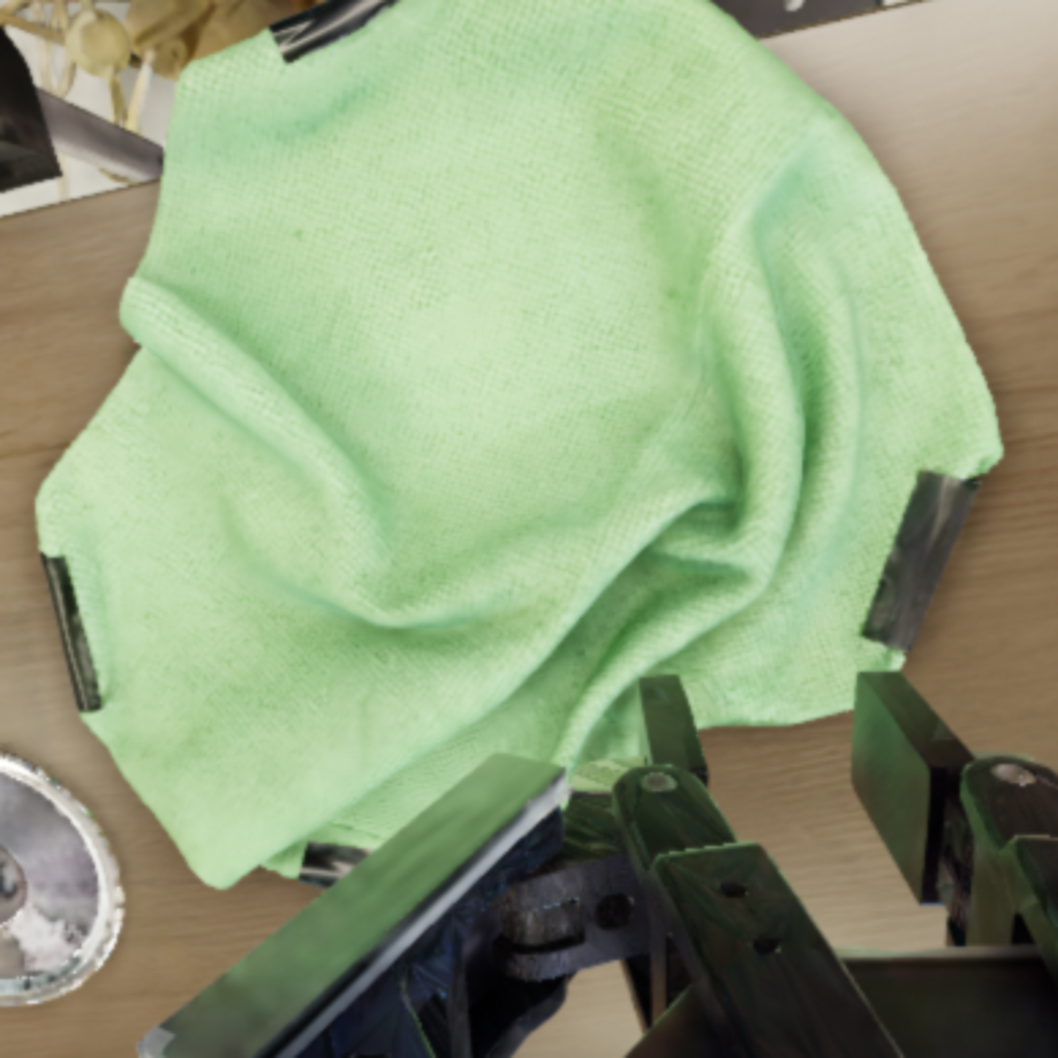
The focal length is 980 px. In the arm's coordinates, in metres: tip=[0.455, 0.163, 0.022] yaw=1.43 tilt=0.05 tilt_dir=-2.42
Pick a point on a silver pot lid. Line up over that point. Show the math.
Silver pot lid: pixel (33, 871)
Where the gripper would land: (713, 598)
Gap right in the picture ~ -0.216 m
Gap up in the picture ~ -0.091 m
Picture right, in the arm's axes = (cos(yaw), sin(yaw)) = (cos(1.43), sin(1.43)) = (0.140, 0.990)
Picture up, in the arm's axes = (-sin(yaw), cos(yaw)) = (-0.990, 0.140)
Move = gap right * picture right + gap up * picture up = -0.216 * (0.140, 0.990) + (-0.091) * (-0.990, 0.140) = (0.060, -0.227) m
Target = tip + move = (0.455, 0.163) + (0.060, -0.227) = (0.515, -0.064) m
Length of the move = sqrt(0.060**2 + (-0.227)**2) = 0.235 m
Lined up before the move (within 0.02 m)? 0.235 >= 0.02, so no
